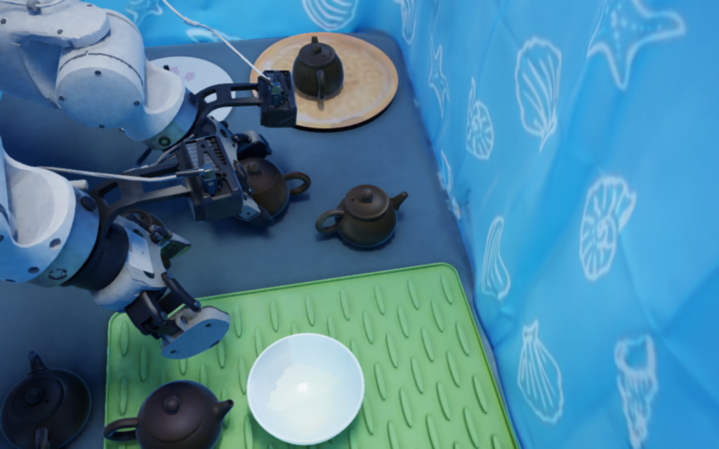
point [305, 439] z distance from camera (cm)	62
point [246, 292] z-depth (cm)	74
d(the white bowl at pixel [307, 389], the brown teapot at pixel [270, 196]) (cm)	24
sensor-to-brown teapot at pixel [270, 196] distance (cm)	78
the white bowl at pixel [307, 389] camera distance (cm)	67
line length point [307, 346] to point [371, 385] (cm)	8
